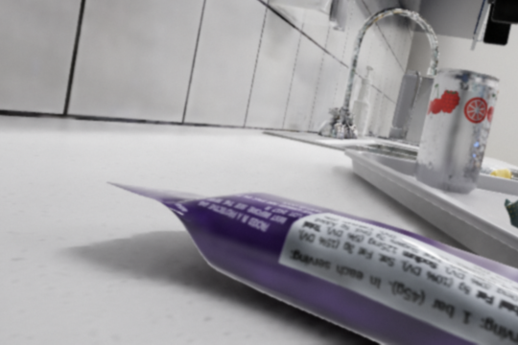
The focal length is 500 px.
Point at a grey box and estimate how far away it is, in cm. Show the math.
Position in the image: (406, 86)
Edge pixels: (398, 128), (410, 73)
Apparent size = √((410 − 398)² + (128 − 73)²) = 56 px
Physical size ≈ 24.9 cm
Depth = focal length × physical size ÷ apparent size = 500 × 24.9 ÷ 56 = 222.3 cm
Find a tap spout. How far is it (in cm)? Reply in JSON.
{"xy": [424, 24], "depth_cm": 119.5}
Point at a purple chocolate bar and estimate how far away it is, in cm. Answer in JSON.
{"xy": [396, 288], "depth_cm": 9.9}
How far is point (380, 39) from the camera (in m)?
1.92
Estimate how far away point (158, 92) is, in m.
0.56
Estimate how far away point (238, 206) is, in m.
0.12
